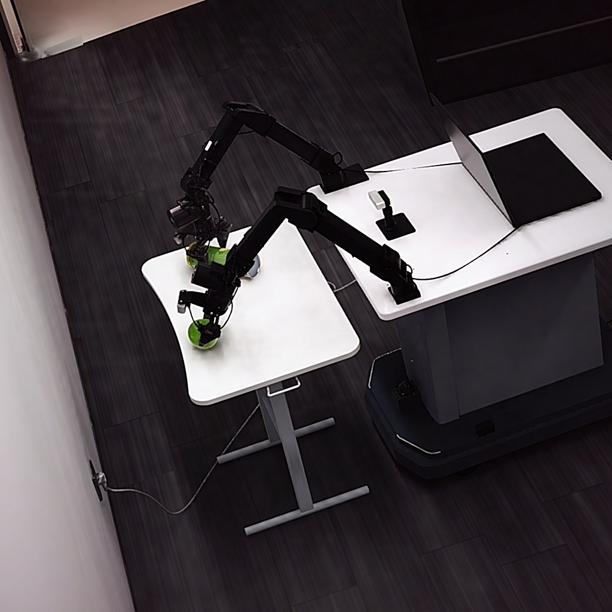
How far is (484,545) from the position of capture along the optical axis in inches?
169.20

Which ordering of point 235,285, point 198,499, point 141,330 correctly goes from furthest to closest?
point 141,330, point 198,499, point 235,285

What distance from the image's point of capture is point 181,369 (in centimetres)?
519.7

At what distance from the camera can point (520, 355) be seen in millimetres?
4474

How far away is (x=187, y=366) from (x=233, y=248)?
1.167ft

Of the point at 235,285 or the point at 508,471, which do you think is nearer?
the point at 235,285

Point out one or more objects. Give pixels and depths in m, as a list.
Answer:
- laptop (522, 173): 4.335 m

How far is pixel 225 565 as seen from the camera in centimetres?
442.5

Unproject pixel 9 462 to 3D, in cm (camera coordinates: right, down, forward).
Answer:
(-47.5, 25.1, 249.4)

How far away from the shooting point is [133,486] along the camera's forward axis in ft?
15.654

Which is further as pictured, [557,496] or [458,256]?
[557,496]

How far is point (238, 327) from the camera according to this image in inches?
165.17

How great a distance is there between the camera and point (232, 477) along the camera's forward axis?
4.716m

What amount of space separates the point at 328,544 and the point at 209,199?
1.032 meters

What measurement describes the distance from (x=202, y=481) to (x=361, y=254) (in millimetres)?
1137

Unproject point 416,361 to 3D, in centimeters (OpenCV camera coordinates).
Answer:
(31.9, 16.0, 450.4)

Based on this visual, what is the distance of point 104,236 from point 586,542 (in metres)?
2.476

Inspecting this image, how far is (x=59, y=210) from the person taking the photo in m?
6.172
